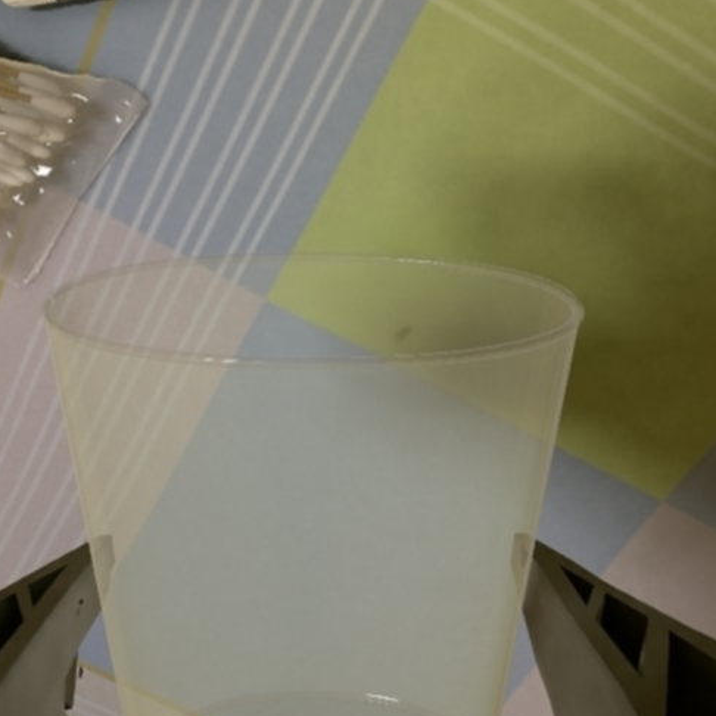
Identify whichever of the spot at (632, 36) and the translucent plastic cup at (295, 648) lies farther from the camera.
spot at (632, 36)
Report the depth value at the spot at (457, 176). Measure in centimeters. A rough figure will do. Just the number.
26
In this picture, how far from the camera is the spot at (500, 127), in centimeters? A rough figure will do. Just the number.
26
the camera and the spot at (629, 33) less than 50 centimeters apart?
Yes
